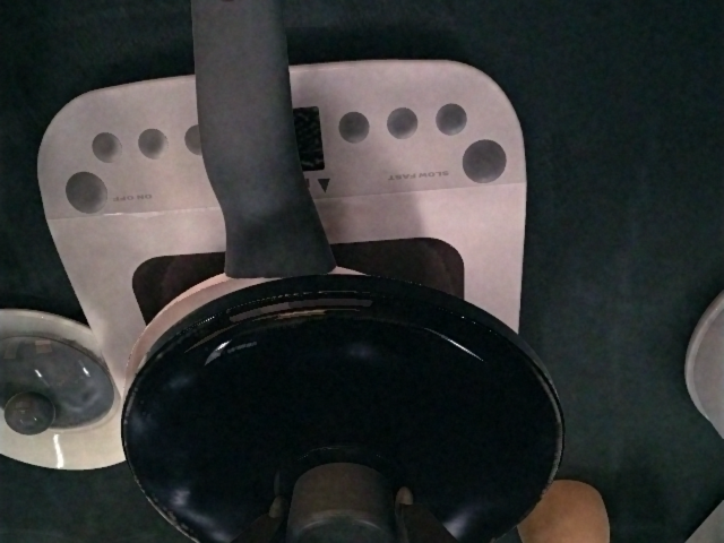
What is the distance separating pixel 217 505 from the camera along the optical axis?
17.0 centimetres

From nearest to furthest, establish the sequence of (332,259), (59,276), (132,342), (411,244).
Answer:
(332,259)
(411,244)
(132,342)
(59,276)

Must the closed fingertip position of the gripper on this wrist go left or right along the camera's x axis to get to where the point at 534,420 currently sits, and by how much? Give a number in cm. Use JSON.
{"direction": "right", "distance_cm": 4.5}

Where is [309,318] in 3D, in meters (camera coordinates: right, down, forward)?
(-0.011, 0.010, 0.134)

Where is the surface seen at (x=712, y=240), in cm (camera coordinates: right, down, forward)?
(13.4, -1.2, 25.1)

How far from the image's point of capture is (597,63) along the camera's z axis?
21.2cm

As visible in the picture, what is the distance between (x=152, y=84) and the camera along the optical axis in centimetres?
19.5

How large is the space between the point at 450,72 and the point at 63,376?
0.199 m

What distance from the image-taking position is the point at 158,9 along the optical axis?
0.667 ft

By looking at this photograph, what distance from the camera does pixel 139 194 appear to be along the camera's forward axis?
0.206 metres

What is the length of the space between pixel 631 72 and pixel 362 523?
164mm

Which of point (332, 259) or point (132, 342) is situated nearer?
point (332, 259)

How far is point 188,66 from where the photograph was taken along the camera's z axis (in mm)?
214

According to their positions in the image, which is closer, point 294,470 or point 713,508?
point 294,470

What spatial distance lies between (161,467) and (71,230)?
91 mm

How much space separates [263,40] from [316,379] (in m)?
0.073

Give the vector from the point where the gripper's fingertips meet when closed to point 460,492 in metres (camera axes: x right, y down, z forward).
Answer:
(0.030, -0.004, 0.002)

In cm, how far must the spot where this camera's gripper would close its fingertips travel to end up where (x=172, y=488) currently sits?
4.3

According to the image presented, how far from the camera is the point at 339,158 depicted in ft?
0.656

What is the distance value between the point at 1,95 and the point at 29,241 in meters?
0.059

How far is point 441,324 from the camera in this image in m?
0.137

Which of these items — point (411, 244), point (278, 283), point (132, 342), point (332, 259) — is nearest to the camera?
point (278, 283)

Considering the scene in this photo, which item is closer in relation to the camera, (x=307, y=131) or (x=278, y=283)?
(x=278, y=283)

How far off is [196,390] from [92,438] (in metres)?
0.200

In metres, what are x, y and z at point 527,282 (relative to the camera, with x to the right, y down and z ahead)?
(0.067, 0.004, 0.264)

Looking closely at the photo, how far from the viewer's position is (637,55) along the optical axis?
0.210m

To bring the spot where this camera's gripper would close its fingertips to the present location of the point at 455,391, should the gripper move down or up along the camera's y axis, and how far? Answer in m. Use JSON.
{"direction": "up", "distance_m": 0.033}
